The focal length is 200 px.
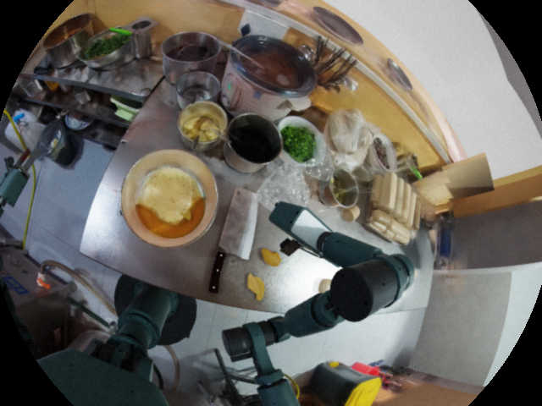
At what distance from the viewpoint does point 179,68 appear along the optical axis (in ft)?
1.468

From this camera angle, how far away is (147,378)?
0.229 metres

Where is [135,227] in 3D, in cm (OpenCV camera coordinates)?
(-29.3, 5.4, 35.0)

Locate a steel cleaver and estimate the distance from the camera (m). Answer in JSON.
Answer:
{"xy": [241, 223], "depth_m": 0.524}

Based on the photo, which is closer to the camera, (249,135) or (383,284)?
(383,284)

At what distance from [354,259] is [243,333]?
0.840ft

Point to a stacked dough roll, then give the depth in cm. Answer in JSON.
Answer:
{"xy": [395, 212], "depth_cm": 63.8}

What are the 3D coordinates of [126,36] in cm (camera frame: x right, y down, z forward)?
(-59.2, -68.2, 42.6)

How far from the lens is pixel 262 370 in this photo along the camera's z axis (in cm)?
27.6

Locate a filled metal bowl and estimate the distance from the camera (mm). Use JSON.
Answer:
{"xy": [159, 183], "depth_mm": 404}

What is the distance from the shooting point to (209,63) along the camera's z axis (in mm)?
484

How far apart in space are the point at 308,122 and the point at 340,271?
548 millimetres

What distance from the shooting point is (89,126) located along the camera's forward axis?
81.9 centimetres

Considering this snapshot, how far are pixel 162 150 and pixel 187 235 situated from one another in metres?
0.206

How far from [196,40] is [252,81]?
0.386 m

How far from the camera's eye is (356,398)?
0.820 metres

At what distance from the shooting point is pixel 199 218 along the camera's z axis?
1.489ft

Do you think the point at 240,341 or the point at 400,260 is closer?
the point at 400,260

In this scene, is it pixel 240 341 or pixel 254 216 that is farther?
pixel 254 216

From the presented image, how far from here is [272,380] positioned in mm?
255
